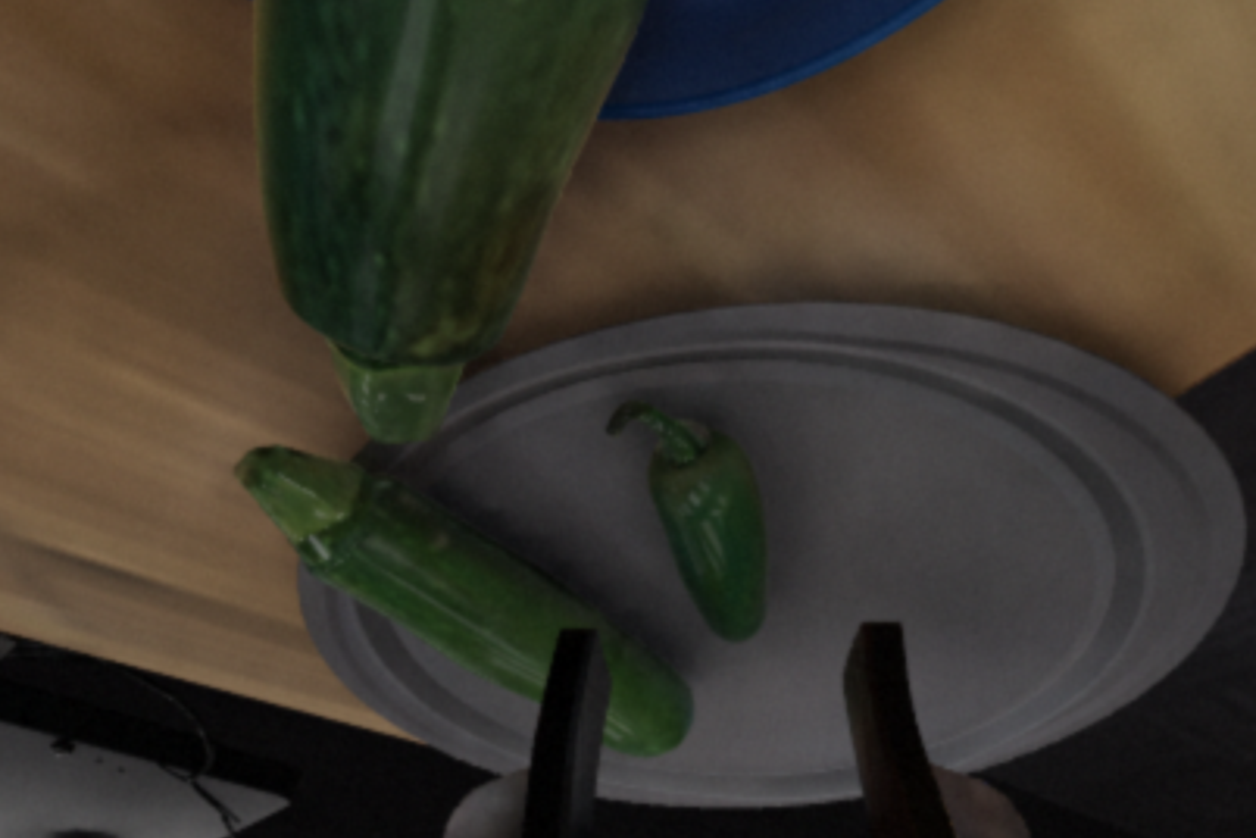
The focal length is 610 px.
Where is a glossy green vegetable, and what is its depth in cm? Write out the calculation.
Location: (726, 558)
Edges: (665, 531), (758, 484)
Span in the image = sqrt((758 - 665)**2 + (531 - 484)**2) = 104 px
Physical span ~ 2.9 cm
Distance from the camera = focal length * physical span / span in the image = 610 * 2.9 / 104 = 17.0 cm
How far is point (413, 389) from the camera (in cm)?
10.5
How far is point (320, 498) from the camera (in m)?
0.15
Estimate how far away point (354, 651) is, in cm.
25.8
